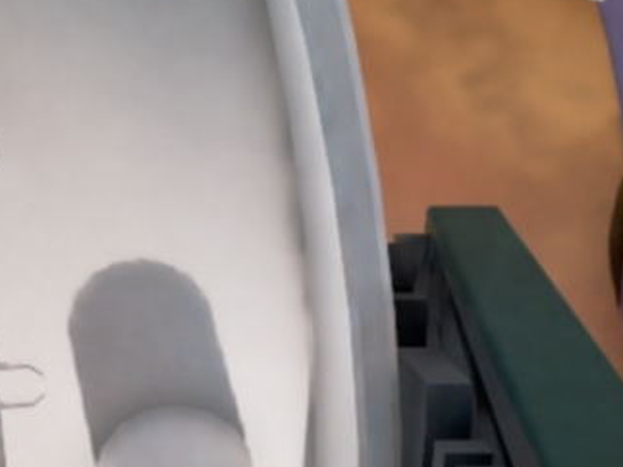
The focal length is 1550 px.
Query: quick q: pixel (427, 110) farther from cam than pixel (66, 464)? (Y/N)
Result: Y
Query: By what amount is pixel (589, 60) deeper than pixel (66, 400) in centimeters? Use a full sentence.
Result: The distance from the camera to pixel (589, 60) exceeds that to pixel (66, 400) by 9.0 centimeters.
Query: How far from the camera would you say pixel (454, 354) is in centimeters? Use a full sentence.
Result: The depth of pixel (454, 354) is 7.3 centimeters.
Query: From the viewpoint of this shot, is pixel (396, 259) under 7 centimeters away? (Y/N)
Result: N
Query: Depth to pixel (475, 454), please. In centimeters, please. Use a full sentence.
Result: From where the picture was taken, pixel (475, 454) is about 6.4 centimeters away.
